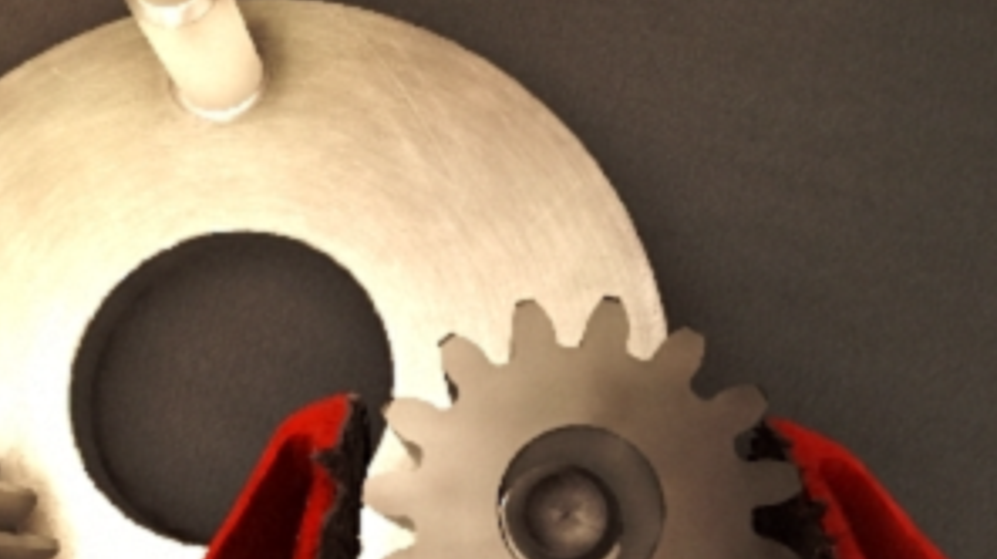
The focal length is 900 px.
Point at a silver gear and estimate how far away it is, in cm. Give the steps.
Pixel: (601, 419)
Edge pixels: (394, 523), (750, 523)
Span in pixels = 750 − 394 = 356 px
Physical span ≈ 3.6 cm
Depth = focal length × physical span / span in pixels = 900 × 3.6 / 356 = 9.1 cm
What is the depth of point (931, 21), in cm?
16.2
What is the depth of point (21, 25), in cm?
16.6
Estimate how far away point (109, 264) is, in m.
0.146
